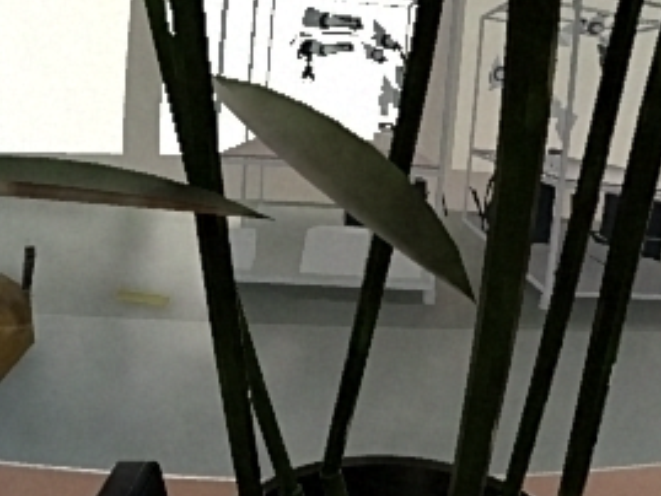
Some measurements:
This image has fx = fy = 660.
> Who's farther from the camera here, the spot at (460, 273) or the spot at (590, 180)?
The spot at (590, 180)
> Estimate the distance between the camera and the spot at (504, 357). Round it.
~7 centimetres
> Who is nearer to the camera, the spot at (369, 263) or the spot at (529, 209)?
The spot at (529, 209)
> quick q: the spot at (657, 94) under 5.4 centimetres from the cam?
No
